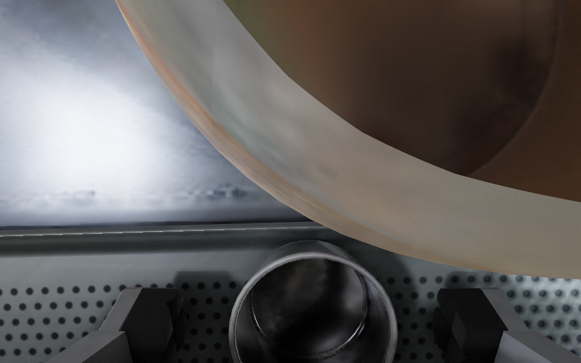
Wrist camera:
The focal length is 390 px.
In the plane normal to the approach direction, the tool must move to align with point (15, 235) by 3 inches left and 1 inch up.
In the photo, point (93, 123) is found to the left of the gripper.
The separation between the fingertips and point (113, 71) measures 4 inches.
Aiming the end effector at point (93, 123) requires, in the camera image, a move up.
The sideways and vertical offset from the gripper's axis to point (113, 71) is 2 inches left and 2 inches up.
